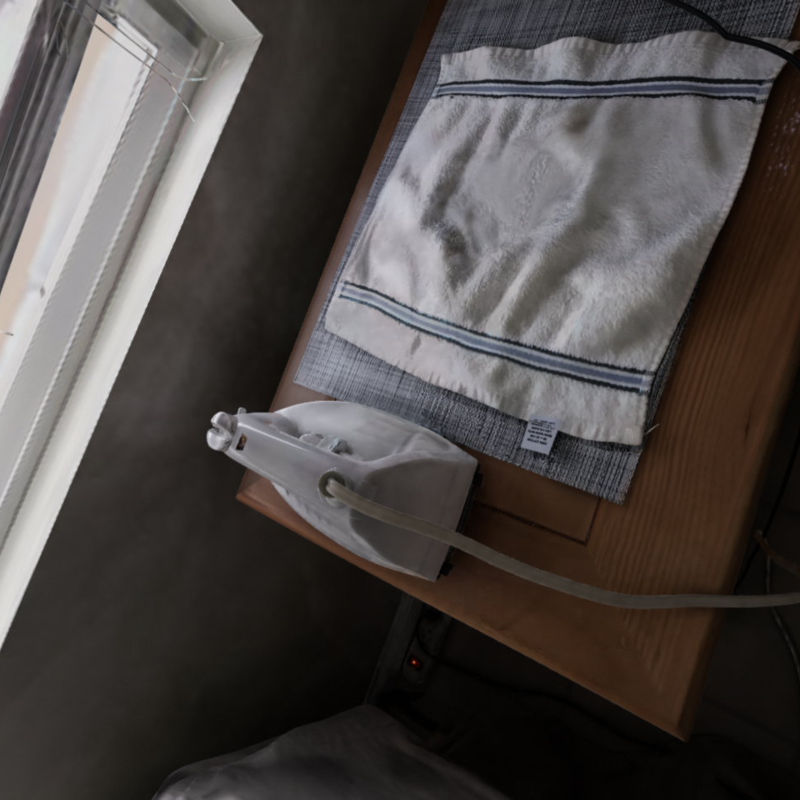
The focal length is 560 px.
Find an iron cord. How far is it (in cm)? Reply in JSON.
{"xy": [373, 511], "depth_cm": 27.4}
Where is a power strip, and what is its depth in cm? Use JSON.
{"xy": [416, 670], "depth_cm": 103.4}
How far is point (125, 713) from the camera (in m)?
0.62
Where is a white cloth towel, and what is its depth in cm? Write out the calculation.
Position in the image: (565, 164)
Edges: (480, 402), (608, 42)
Apparent span = sqrt((608 - 480)^2 + (402 - 42)^2) = 382 px
Physical span ≈ 32.1 cm
Depth = focal length * physical span / apparent span = 560 * 32.1 / 382 = 47.1 cm
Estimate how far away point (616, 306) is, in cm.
38.7
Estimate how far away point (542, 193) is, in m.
0.46
